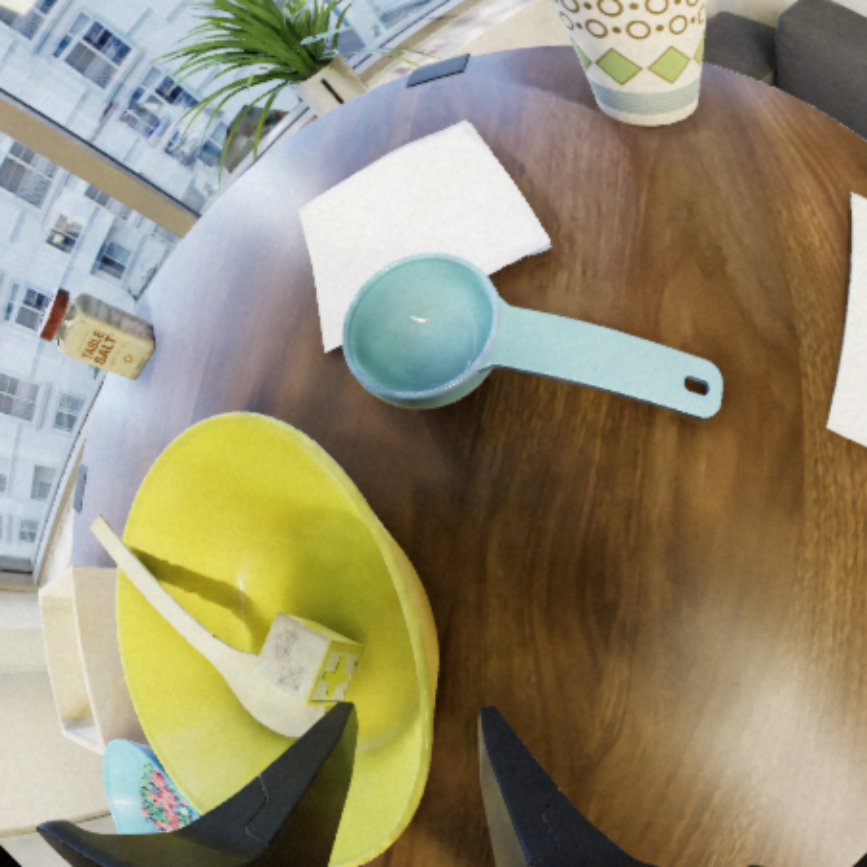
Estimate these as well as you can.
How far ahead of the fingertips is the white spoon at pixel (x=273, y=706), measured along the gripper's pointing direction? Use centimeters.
6.3 cm
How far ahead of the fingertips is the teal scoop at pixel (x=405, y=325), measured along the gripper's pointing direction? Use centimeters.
10.9 cm
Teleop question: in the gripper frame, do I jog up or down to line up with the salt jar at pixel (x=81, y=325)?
up
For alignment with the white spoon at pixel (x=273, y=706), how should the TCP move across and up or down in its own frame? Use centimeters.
left: 7.6 cm, down: 6.9 cm
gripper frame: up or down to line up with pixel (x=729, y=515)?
up
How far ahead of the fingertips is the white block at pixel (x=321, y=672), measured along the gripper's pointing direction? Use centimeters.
4.2 cm
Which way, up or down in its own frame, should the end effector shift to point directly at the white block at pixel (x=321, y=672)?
down
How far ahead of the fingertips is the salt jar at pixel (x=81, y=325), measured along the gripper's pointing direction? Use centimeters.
17.5 cm
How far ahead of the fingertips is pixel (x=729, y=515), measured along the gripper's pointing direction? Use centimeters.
3.9 cm
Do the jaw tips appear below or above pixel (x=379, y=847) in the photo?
above
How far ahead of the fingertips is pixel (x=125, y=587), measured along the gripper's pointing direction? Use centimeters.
6.5 cm
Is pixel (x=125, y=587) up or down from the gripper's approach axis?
down
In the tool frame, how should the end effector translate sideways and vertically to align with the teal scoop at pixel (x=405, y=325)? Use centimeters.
left: 1.1 cm, up: 10.4 cm
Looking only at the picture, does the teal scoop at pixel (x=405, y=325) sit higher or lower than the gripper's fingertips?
higher
